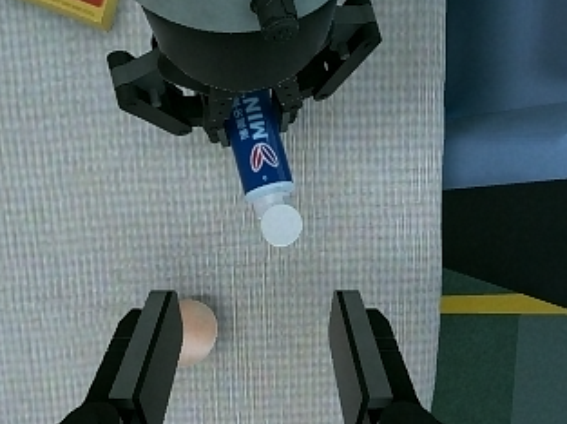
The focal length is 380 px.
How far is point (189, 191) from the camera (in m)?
0.39
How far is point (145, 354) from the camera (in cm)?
9.1
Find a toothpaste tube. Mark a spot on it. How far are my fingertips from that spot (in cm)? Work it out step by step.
Where the fingertips would meet: pixel (255, 322), depth ≈ 11.4 cm
Toothpaste tube: pixel (259, 125), depth ≈ 25.2 cm
Ahead = object depth - fingertip depth = 25.2 - 11.4 = 13.8 cm
Right of the fingertips ≈ -0.1 cm
Down from the fingertips ≈ -10.6 cm
Straight-line distance = √(ahead² + right² + down²) = √(13.8² + (-0.1)² + (-10.6)²) = 17.4 cm
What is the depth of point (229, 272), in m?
0.40
